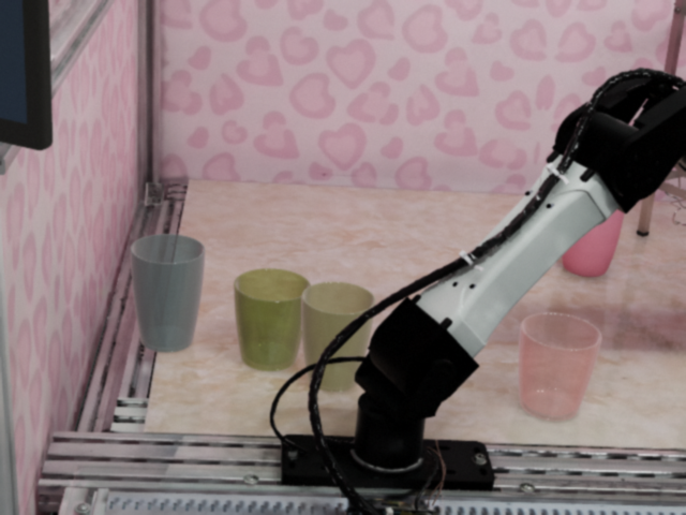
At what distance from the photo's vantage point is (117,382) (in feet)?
4.27

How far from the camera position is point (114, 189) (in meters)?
1.54

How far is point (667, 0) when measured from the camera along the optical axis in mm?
1753

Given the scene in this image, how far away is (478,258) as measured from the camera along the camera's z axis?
1056 millimetres

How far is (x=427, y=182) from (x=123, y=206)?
1.594 feet

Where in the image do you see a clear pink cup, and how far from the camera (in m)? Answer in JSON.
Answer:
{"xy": [569, 366], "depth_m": 1.171}

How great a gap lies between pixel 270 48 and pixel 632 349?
718 millimetres

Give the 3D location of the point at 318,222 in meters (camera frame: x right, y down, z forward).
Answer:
(-0.034, -0.049, 1.655)

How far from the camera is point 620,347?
1.38 metres

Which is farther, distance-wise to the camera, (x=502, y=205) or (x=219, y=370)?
(x=502, y=205)

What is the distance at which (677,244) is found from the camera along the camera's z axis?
1.68 m

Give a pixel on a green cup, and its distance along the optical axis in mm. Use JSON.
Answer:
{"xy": [257, 338], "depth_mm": 1236}

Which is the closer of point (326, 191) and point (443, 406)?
point (443, 406)

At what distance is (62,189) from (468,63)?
802 millimetres

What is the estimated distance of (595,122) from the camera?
1.08m

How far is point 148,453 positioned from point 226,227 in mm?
557

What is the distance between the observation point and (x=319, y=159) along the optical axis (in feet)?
5.96

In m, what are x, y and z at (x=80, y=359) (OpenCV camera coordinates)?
(-0.294, 0.115, 1.310)

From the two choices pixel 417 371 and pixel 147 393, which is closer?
pixel 417 371

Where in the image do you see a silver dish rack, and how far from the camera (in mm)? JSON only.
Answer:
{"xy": [671, 57], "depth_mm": 1593}
